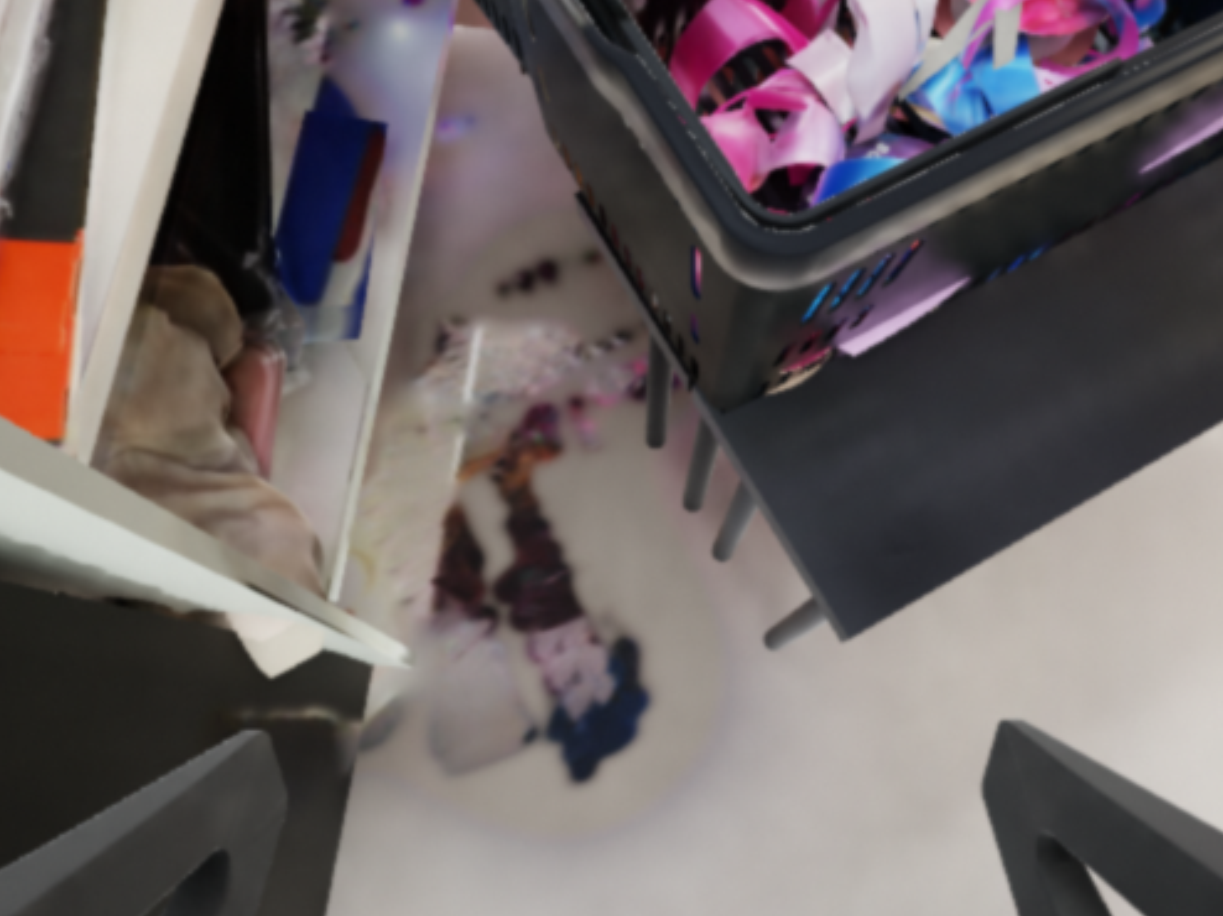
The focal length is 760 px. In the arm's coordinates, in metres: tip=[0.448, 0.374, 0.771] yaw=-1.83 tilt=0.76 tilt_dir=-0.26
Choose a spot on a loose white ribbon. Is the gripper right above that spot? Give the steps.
Loose white ribbon: pixel (877, 6)
Going straight down, the gripper lands at: (637, 734)
Gap right in the image: about 0.131 m
Gap up in the image: about 0.374 m
Image right, in the arm's axes = (cos(yaw), sin(yaw)) = (cos(-1.83), sin(-1.83)) = (-0.256, -0.967)
Image up, in the arm's axes = (-sin(yaw), cos(yaw)) = (0.967, -0.256)
Move = gap right * image right + gap up * image up = 0.131 * (-0.256, -0.967) + 0.374 * (0.967, -0.256) = (0.328, -0.222) m
New position = tip + move = (0.448, 0.374) + (0.328, -0.222) = (0.776, 0.152) m
Length of the move = sqrt(0.328^2 + (-0.222)^2) = 0.396 m
Lined up (within 0.02 m)? 0.396 >= 0.02, so no
